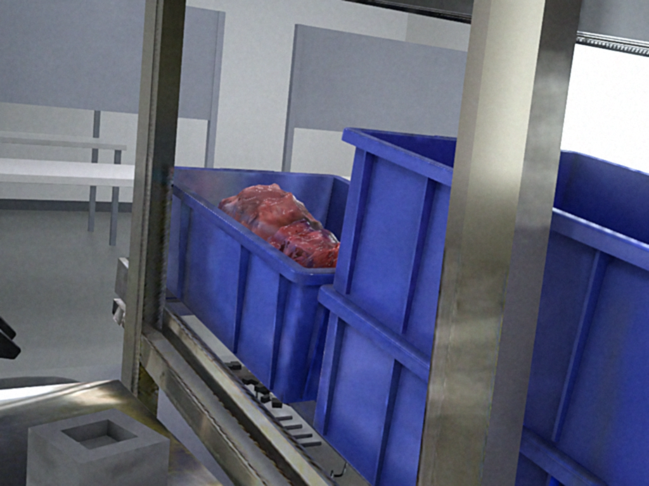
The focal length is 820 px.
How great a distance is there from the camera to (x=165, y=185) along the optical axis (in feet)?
3.646

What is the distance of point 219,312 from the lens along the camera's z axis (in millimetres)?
1084

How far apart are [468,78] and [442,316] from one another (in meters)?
0.175

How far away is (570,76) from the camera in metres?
0.543

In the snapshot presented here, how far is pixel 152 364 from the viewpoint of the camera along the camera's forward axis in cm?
110.4

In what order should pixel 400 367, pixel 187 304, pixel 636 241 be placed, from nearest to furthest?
pixel 636 241 < pixel 400 367 < pixel 187 304

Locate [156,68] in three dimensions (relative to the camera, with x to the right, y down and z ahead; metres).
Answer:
(-0.222, -0.231, 1.083)

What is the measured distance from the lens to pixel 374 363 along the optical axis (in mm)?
811

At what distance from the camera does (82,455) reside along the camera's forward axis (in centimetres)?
69.0

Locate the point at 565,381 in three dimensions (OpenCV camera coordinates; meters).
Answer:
(0.175, 0.101, 0.592)

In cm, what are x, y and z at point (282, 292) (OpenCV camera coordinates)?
(-4.8, 5.6, 92.6)

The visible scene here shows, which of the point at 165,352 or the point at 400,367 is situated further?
the point at 165,352

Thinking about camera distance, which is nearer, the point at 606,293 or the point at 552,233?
the point at 606,293

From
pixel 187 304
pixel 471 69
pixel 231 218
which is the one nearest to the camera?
pixel 471 69

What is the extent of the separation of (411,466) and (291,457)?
14.2 centimetres

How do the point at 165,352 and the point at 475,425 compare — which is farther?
the point at 165,352

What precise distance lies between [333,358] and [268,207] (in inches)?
13.72

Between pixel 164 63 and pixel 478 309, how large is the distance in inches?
26.13

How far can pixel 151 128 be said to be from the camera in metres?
1.102

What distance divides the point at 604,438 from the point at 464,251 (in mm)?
163

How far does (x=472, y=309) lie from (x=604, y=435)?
5.00 inches

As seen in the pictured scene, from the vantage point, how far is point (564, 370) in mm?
602

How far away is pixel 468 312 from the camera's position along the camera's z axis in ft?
1.905
